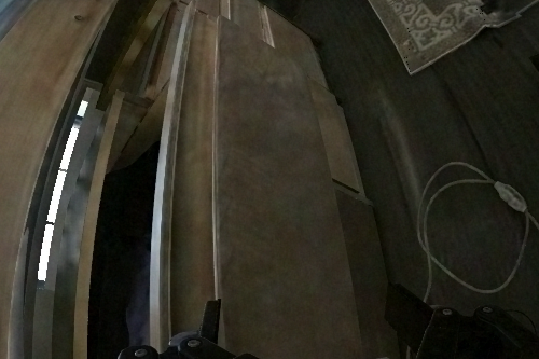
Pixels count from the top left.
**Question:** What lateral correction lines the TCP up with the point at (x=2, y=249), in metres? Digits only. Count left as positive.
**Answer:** 0.226

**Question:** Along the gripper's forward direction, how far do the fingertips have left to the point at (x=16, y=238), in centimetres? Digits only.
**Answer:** 6.0

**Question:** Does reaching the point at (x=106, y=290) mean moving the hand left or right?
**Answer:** left

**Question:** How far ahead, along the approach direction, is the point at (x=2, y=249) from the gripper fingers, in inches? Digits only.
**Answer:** 1.9

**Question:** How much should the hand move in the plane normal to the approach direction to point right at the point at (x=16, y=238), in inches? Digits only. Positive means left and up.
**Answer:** (8.6, 0.8)

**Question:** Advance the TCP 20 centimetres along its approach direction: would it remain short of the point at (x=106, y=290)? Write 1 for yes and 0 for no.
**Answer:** 1

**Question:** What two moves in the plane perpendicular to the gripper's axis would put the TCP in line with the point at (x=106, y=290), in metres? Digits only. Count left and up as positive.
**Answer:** (0.262, -0.133)

